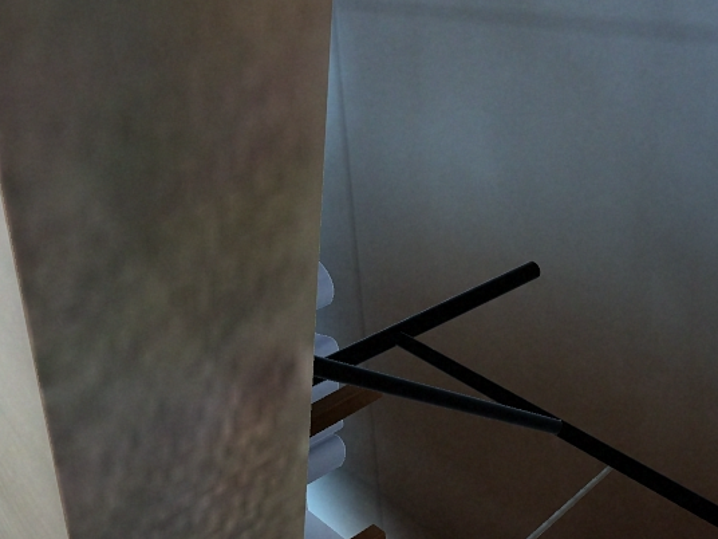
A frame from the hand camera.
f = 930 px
Is it the spot at 326,412 or the spot at 654,174 that's farther from the camera? Answer: The spot at 326,412.
The spot at 632,414 or the spot at 338,207, which one's closer? Answer: The spot at 632,414.
Report the point-to-point distance between the spot at 632,414 and the spot at 584,429. Answer: Roughly 8.2 centimetres.
